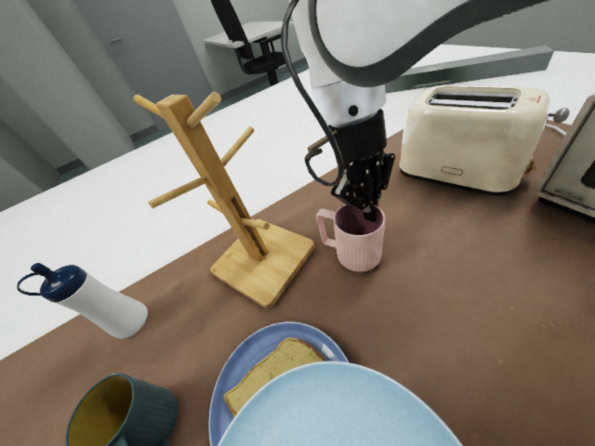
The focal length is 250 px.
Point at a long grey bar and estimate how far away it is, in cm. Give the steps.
Position in the image: (525, 57)
Endpoints: (467, 58), (471, 80)
Size in pixels = √((471 - 467)² + (80 - 58)²) = 22 px
Physical size ≈ 7.2 cm
Depth = focal length · physical size / size in pixels = 250 · 7.2 / 22 = 81.8 cm
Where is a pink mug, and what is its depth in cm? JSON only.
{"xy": [360, 232], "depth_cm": 47.9}
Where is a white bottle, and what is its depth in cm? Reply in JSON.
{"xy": [129, 314], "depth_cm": 45.0}
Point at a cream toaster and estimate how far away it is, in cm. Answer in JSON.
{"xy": [489, 137], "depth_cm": 43.4}
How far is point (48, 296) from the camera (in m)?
0.358
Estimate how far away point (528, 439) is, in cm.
27.0
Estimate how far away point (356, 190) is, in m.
0.398
